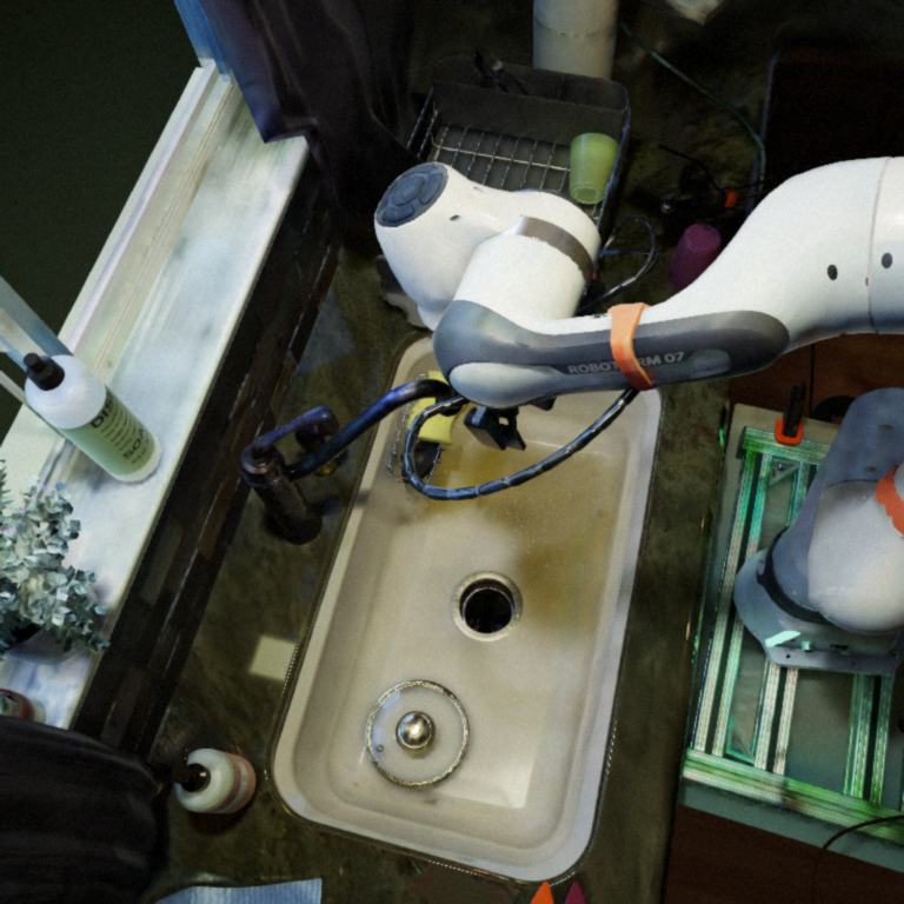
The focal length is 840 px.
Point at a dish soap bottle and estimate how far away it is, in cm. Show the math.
Location: (112, 438)
Edge pixels: (71, 441), (117, 396)
Span in pixels = √((117 − 71)² + (441 − 396)²) = 64 px
Physical span ≈ 6.2 cm
Distance from the camera = focal length × physical span ÷ span in pixels = 840 × 6.2 ÷ 64 = 81.4 cm
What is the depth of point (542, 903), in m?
0.95
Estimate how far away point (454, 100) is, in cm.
134.4
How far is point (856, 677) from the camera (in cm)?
112.1
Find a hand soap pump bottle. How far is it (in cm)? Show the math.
Location: (221, 799)
Edge pixels: (214, 750), (214, 813)
Span in pixels = 813 − 750 = 63 px
Physical span ≈ 7.1 cm
Distance from the camera = focal length × physical span ÷ span in pixels = 840 × 7.1 ÷ 63 = 94.7 cm
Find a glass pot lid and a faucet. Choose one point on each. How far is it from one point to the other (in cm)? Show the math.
Glass pot lid: pixel (413, 745), depth ≈ 121.9 cm
Faucet: pixel (301, 527), depth ≈ 113.3 cm
Gap in the image plane ≈ 35.5 cm
Depth gap = 121.9 − 113.3 = 8.6 cm
Total distance = √(gap in the image plane² + depth gap²) = √(35.5² + 8.6²) = 36.5 cm
